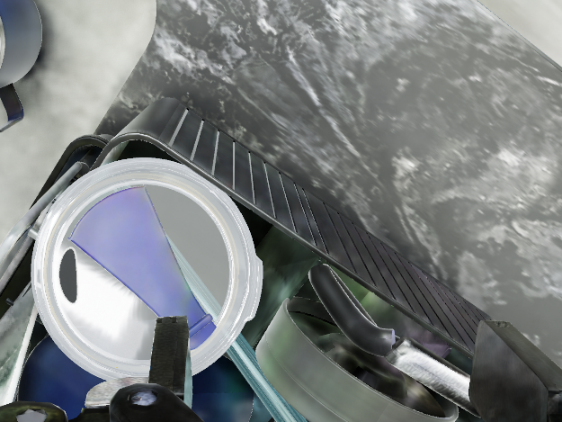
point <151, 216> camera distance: 26.6 cm
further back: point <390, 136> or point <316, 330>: Point <390, 136>
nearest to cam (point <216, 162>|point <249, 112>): Point <216, 162>
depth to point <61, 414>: 10.8 cm
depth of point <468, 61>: 41.1 cm
